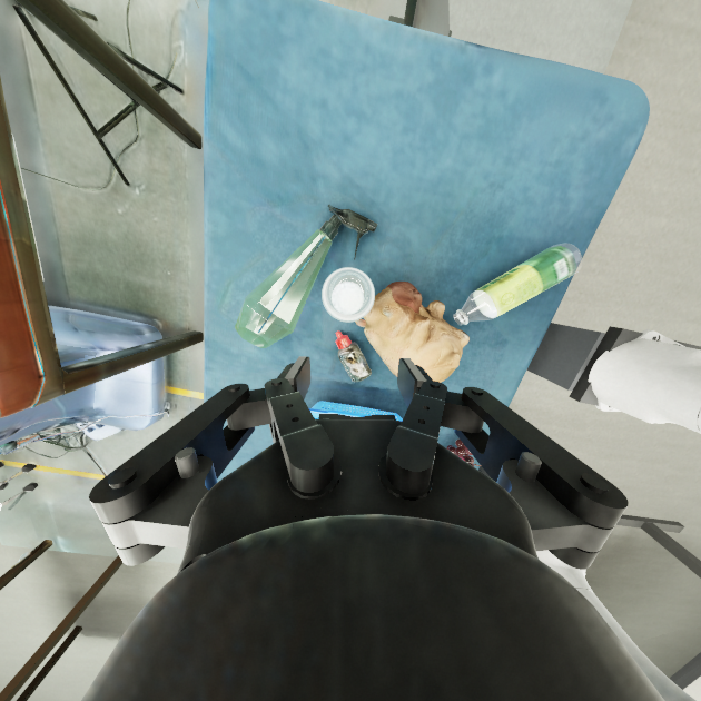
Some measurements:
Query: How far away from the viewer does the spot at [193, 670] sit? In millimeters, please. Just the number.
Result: 17
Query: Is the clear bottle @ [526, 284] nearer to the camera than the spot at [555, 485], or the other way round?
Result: spot at [555, 485]
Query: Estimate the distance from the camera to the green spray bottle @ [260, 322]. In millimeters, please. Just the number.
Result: 354
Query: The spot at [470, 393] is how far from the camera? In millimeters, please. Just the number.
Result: 101
